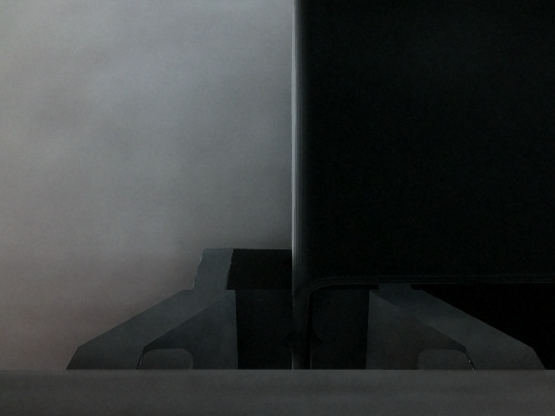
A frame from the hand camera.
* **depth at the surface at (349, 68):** 10.5 cm
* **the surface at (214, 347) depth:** 9.1 cm
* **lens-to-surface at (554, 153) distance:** 9.4 cm
